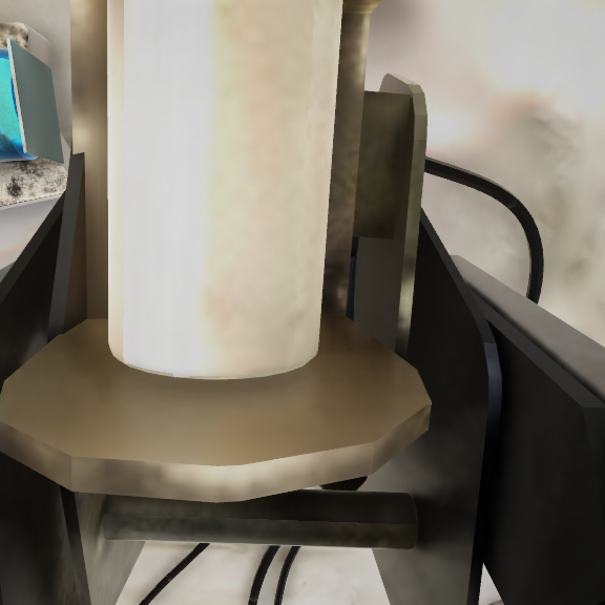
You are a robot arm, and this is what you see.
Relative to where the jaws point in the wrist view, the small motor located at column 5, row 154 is 17 millimetres up.
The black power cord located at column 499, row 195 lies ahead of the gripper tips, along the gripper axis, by 101 millimetres.
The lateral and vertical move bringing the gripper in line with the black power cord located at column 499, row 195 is 87 millimetres to the right and 2 millimetres up.
